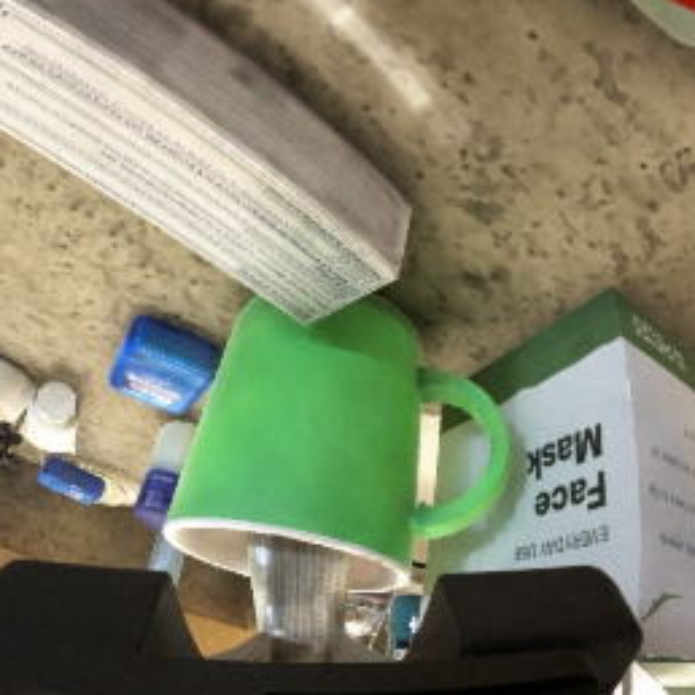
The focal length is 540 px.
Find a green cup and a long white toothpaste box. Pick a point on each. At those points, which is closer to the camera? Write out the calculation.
Green cup: pixel (311, 435), depth ≈ 14.1 cm
Long white toothpaste box: pixel (289, 173), depth ≈ 10.6 cm
Compare the depths: 10.6 < 14.1
Closer to the camera: long white toothpaste box
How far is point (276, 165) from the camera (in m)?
0.104
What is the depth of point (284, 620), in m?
0.146
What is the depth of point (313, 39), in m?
0.099
